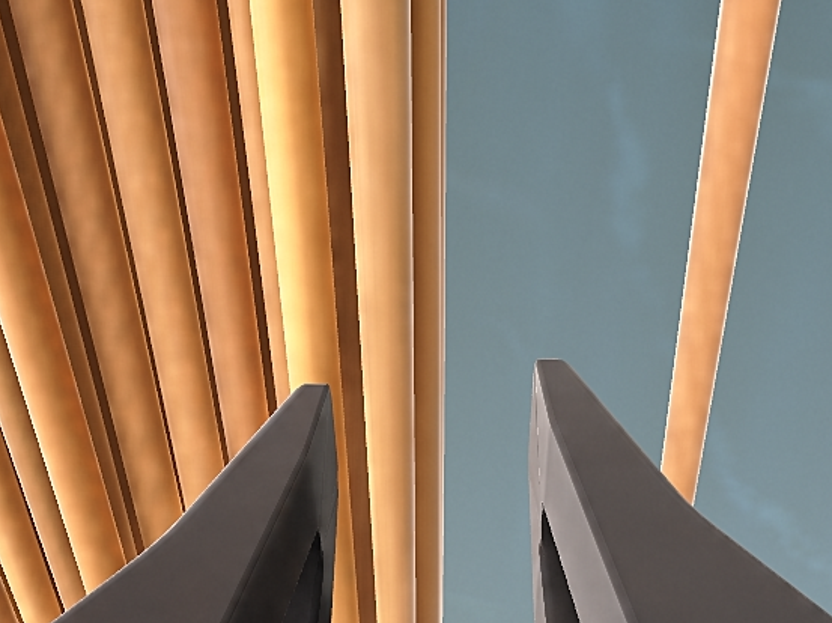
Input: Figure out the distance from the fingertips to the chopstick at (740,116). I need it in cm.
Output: 6 cm
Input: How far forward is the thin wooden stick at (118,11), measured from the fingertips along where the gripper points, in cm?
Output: 3 cm
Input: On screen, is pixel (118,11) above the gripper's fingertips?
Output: yes
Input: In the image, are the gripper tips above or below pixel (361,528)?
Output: above
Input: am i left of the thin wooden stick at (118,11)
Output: no
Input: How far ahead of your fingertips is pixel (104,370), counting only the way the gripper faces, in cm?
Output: 3 cm
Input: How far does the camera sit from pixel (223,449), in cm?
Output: 16 cm
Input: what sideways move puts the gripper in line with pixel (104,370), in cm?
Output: left 4 cm
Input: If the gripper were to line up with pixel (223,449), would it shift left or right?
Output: left
